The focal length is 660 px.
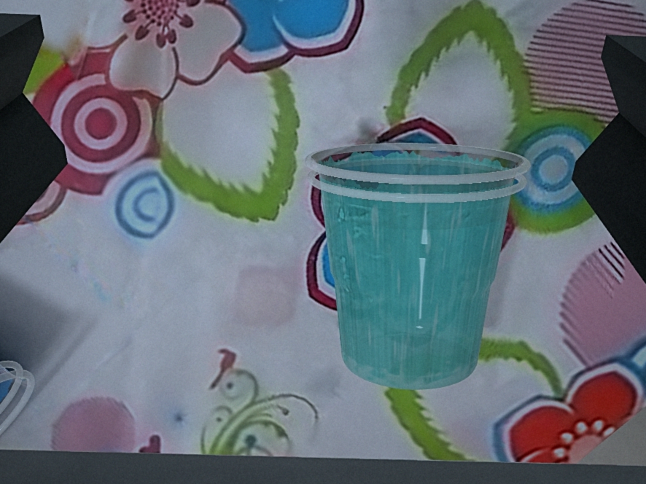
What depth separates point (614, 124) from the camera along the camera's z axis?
0.093 metres

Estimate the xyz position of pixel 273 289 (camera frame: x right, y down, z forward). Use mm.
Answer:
(-21, 20, 277)

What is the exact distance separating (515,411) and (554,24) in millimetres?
163

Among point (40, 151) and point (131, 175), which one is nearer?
point (40, 151)

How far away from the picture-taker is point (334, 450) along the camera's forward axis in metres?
0.283

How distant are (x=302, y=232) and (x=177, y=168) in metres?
0.058

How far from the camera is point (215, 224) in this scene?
0.275m

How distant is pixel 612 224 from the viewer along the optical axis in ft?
0.277

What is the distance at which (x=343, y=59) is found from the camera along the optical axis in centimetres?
26.8

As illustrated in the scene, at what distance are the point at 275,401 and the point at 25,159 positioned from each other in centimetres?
21.0

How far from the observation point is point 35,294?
0.910 ft

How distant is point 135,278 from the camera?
27.7 cm

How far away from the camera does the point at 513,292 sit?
0.277 metres

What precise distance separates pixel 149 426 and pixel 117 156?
11.5 cm

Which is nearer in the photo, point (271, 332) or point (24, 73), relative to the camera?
point (24, 73)

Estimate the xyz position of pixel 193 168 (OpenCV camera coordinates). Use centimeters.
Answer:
(-5.3, -3.1, 27.2)

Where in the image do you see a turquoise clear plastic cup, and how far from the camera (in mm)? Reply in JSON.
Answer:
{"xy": [433, 302], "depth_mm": 216}
